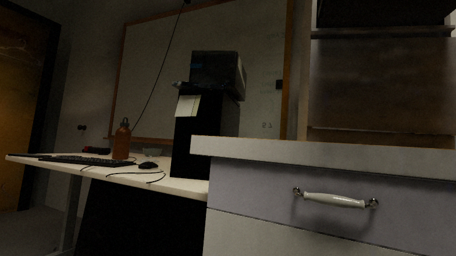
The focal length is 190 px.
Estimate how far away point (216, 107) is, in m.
0.83
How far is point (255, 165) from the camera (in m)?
0.41
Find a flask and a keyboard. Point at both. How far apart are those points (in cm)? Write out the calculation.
Flask: pixel (124, 144), depth: about 129.1 cm
Keyboard: pixel (63, 159), depth: about 101.3 cm
Gap across the image: about 14.4 cm
Depth gap = 129.1 - 101.3 = 27.8 cm
Total distance = sqrt(gap across the image^2 + depth gap^2) = sqrt(14.4^2 + 27.8^2) = 31.3 cm
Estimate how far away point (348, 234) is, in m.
0.33
